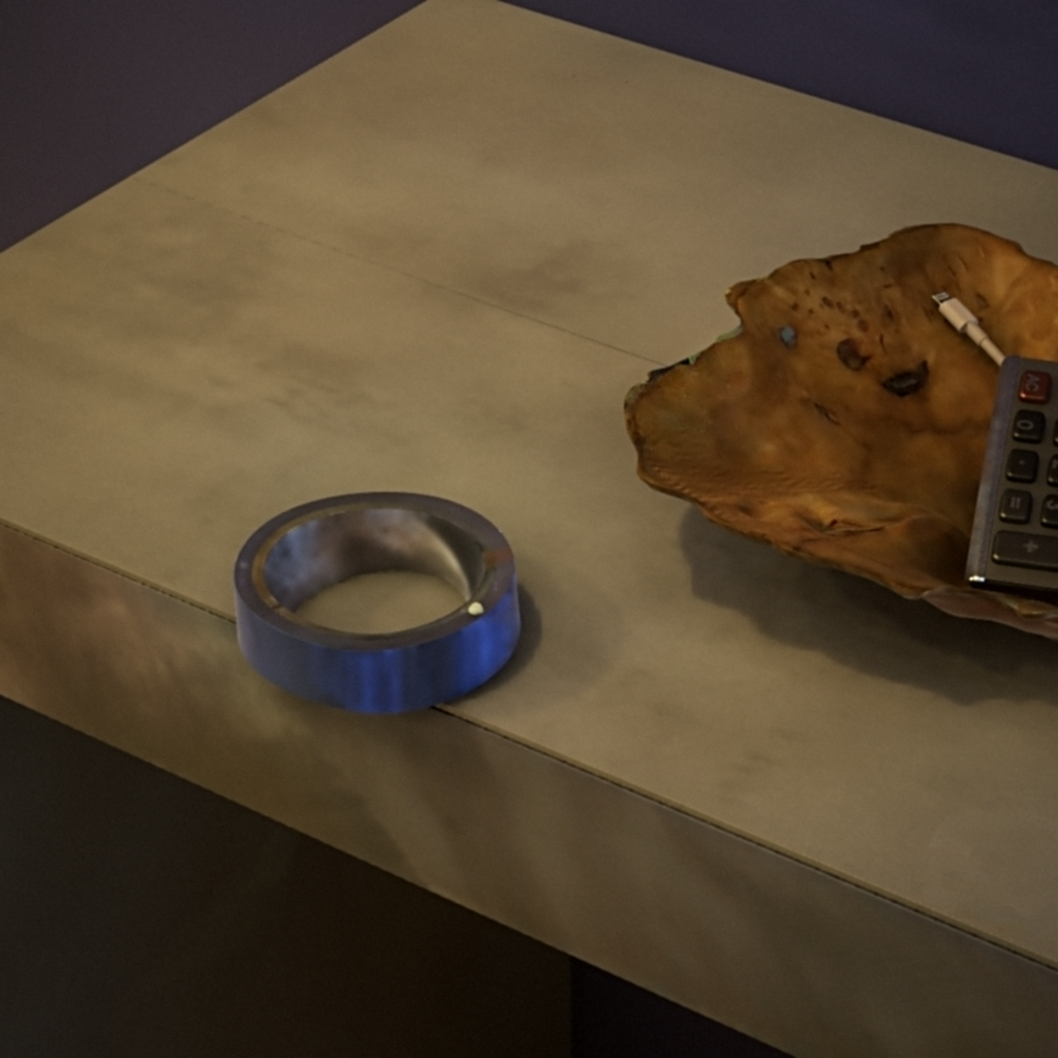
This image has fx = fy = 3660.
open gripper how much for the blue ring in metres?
0.09
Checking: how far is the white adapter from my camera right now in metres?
1.34
